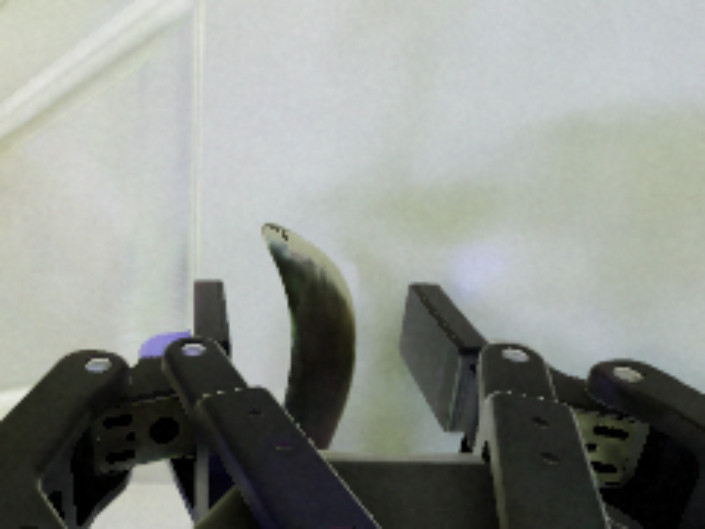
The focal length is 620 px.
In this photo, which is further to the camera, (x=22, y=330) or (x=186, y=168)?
(x=22, y=330)

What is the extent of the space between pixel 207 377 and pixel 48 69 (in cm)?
33.6

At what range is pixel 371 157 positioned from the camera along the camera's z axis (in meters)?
0.22

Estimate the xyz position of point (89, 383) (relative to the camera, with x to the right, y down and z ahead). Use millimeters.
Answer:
(-46, 21, 102)

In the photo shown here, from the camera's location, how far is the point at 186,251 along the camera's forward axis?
26.8cm

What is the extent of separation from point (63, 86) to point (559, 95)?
0.30 metres

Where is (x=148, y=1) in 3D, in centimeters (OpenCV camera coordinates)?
(-11.0, -14.1, 32.4)

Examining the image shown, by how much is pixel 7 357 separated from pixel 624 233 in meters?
0.29

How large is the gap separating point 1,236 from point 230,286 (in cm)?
19.8

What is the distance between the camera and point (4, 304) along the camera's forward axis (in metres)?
0.32

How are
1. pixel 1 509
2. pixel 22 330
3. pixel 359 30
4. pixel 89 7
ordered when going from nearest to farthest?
pixel 1 509, pixel 359 30, pixel 22 330, pixel 89 7

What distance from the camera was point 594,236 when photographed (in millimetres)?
179

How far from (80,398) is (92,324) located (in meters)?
0.19

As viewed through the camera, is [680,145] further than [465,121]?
No

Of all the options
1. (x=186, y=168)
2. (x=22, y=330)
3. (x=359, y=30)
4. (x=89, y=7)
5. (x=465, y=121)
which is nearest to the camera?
(x=465, y=121)

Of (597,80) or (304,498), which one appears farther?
(597,80)

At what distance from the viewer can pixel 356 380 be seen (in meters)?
0.20

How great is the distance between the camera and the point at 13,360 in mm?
302

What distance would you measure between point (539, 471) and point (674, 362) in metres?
0.08

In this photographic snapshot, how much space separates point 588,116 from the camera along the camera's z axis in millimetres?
188

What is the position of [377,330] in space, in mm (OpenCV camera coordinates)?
(6, 21, 200)

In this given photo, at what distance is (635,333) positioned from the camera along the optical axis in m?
0.17

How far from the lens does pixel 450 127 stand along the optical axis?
0.681 feet
